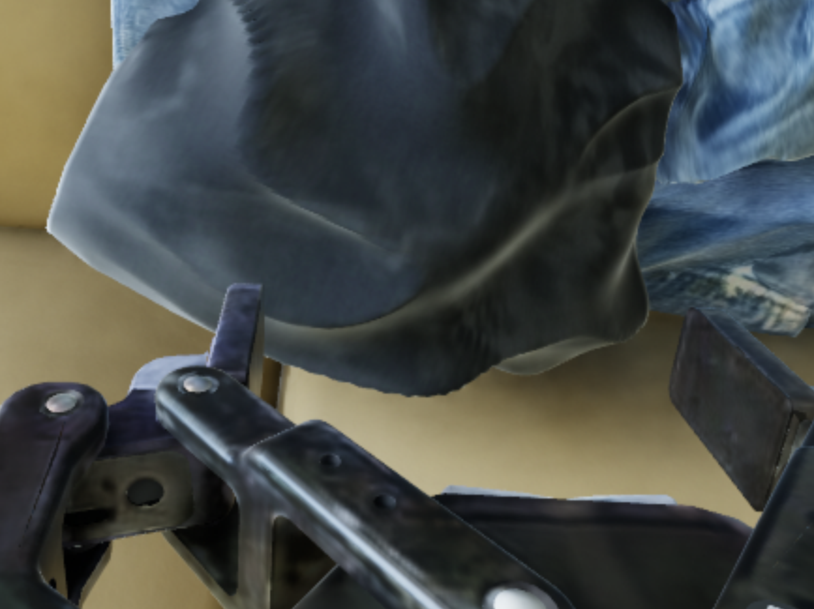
> Does the black cloth at x=323, y=96 sit on the left-hand side of the gripper in this picture?
Yes
> What's the forward offset of the black cloth at x=323, y=96 from the fingertips along the tool axis?
About 0.078 meters
> Relative to my fingertips, how far to the side is the spot at x=559, y=109?
0.042 meters right
